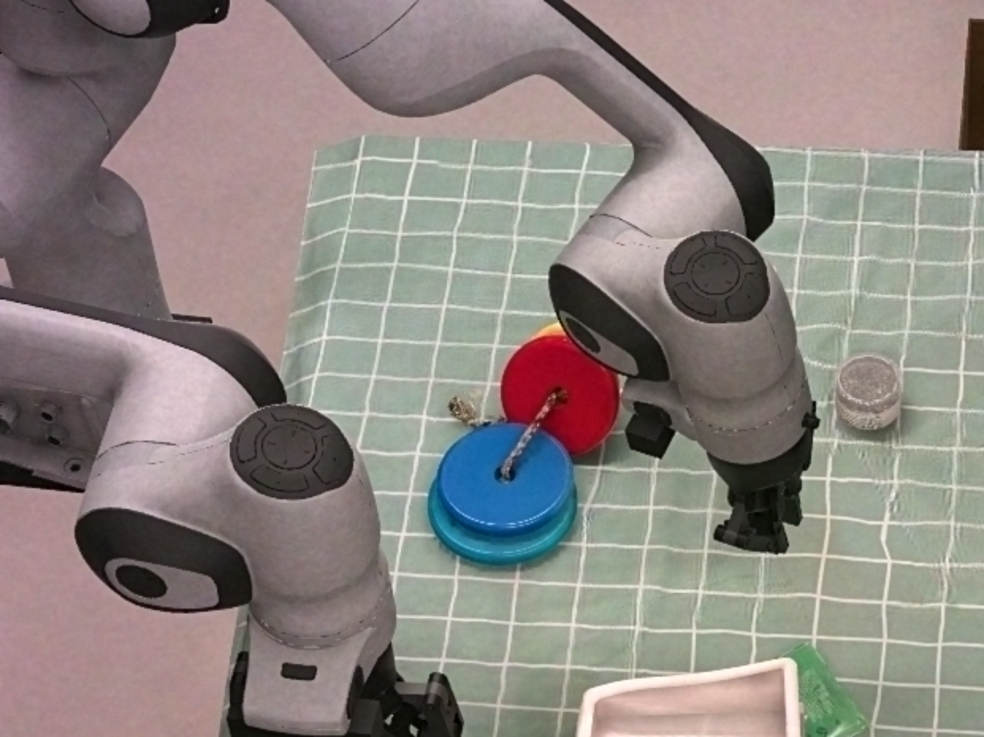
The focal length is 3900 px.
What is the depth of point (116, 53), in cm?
272.6
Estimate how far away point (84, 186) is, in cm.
282.2
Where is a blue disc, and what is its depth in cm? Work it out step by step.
Pixel: (466, 458)
Edges: (436, 480), (573, 480)
Size in the image = 573 - 436 = 137 px
Real size ≈ 10.7 cm
Distance from the camera = focal length * real size / size in the image = 3900 * 10.7 / 137 = 304.6 cm
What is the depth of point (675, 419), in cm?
271.0
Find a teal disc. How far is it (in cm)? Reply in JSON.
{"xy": [493, 555], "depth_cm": 301.9}
